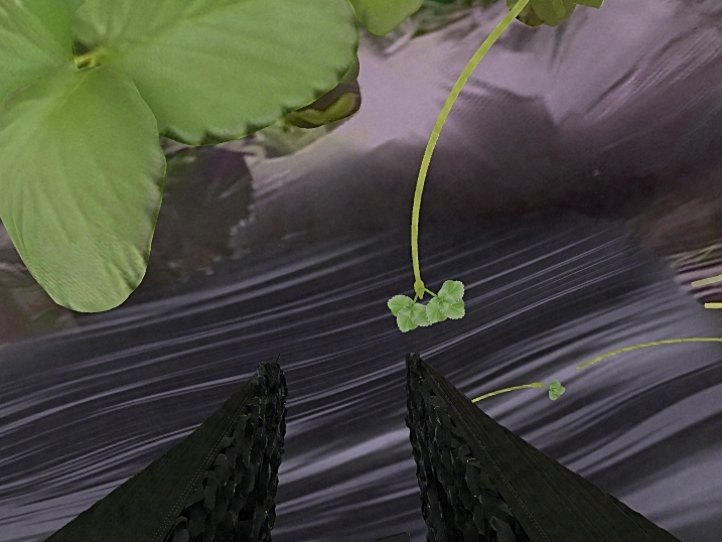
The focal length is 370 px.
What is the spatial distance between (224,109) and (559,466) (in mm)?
116

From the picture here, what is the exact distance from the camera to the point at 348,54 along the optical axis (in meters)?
0.118

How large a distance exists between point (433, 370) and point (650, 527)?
4.8 cm

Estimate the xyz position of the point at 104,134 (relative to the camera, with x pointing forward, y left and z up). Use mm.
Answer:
(101, 72, 37)

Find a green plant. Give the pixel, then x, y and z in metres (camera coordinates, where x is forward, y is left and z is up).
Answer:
[400, 307], at (0.245, -0.023, -0.025)

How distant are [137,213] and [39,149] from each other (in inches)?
1.48

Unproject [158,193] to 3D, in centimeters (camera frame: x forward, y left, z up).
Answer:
(9.6, 5.4, 2.0)

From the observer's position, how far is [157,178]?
9.6cm

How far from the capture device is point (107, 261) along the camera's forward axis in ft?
0.324

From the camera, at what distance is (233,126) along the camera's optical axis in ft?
0.357

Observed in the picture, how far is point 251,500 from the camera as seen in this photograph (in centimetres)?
7.6

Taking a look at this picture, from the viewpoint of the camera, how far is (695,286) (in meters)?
0.485

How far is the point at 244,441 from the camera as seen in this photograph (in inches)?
2.56

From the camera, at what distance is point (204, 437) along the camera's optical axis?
2.33 inches

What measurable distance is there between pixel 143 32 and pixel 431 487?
145mm
